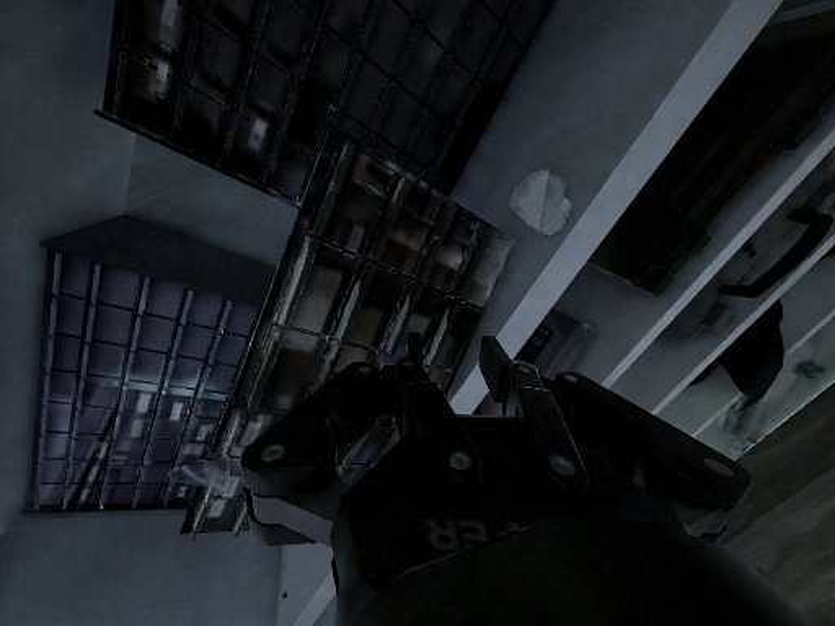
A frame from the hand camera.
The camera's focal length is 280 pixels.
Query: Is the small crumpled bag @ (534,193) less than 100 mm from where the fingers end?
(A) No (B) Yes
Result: (A)
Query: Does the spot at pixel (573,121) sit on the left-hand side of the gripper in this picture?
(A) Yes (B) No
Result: (B)
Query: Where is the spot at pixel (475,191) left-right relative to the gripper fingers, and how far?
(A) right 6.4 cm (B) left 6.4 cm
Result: (A)
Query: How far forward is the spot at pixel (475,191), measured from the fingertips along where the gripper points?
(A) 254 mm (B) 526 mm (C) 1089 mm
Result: (A)
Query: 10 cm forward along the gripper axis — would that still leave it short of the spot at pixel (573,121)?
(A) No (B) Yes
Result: (B)
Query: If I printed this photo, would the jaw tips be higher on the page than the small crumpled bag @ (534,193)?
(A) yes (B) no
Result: (B)
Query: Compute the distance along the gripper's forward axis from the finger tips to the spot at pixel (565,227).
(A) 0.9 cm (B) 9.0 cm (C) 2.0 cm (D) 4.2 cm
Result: (B)
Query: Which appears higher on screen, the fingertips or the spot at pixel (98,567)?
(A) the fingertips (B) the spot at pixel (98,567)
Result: (A)
